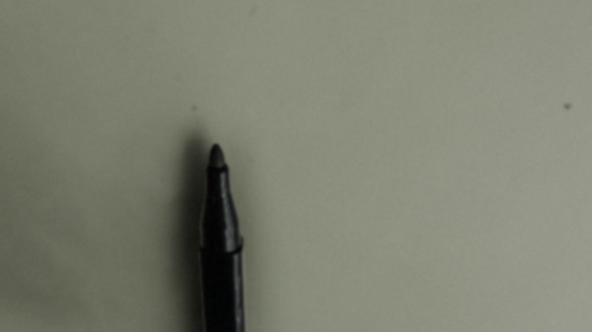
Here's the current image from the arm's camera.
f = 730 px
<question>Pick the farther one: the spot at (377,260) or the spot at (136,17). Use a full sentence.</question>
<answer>Seen from the camera, of the spot at (377,260) and the spot at (136,17) the further one is the spot at (377,260).</answer>
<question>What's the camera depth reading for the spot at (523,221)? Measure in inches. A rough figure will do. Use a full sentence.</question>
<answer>Along the camera's viewing axis, the spot at (523,221) is 6 in out.</answer>
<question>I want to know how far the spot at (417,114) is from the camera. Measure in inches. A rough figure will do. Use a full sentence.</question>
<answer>From the viewpoint of this photo, the spot at (417,114) is 6 in away.</answer>
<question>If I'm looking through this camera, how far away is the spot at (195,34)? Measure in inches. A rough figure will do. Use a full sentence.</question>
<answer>Seen from the camera, the spot at (195,34) lies at a depth of 6 in.</answer>
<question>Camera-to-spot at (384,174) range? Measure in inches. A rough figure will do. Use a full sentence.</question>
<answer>From the lens, the spot at (384,174) is about 6 in away.</answer>
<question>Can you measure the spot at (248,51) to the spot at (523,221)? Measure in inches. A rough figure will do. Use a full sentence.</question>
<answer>The spot at (523,221) lies at a distance from the spot at (248,51) of about 3 in.</answer>
